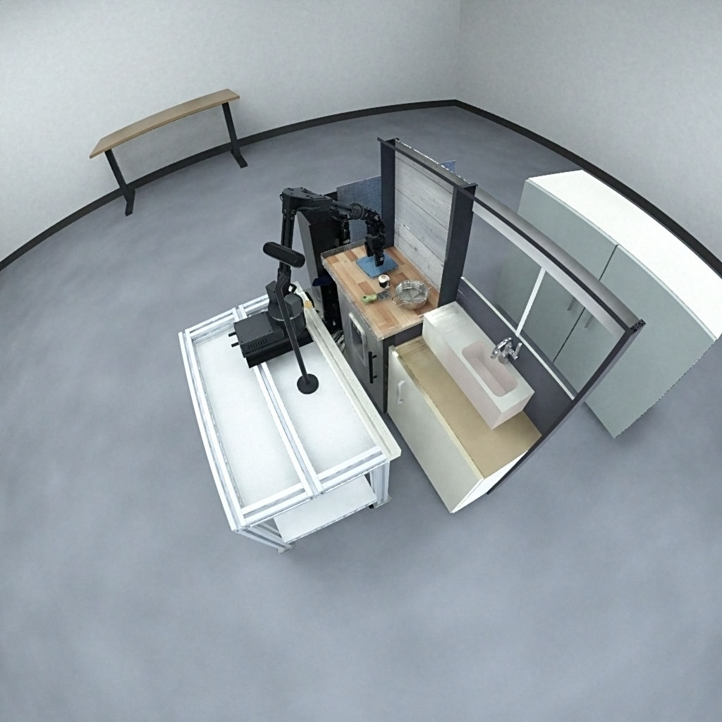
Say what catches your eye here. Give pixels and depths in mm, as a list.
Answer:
- white cabinet (445, 468): 980 mm
- silver metal pot (409, 298): 1025 mm

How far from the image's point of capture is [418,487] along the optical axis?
120.7cm

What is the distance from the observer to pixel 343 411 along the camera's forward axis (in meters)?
0.89

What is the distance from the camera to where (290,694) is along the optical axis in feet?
2.59

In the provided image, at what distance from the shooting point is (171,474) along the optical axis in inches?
49.66

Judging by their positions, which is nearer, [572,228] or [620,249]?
[620,249]

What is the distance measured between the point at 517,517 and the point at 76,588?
5.887 ft

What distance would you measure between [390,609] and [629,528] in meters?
0.96

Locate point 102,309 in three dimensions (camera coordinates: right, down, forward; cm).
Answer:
(-166.0, -32.8, 187.5)

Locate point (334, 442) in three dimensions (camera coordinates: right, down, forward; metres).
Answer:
(-0.063, 0.194, 0.840)

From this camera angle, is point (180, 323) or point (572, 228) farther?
point (180, 323)

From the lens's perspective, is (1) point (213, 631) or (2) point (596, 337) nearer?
(1) point (213, 631)

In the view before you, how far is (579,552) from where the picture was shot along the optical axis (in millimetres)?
998

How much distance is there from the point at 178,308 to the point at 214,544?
4.208ft

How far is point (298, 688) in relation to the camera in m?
0.80

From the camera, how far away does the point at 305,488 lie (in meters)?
0.74

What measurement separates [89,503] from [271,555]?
89.3 centimetres

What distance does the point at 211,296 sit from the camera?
184.0 cm
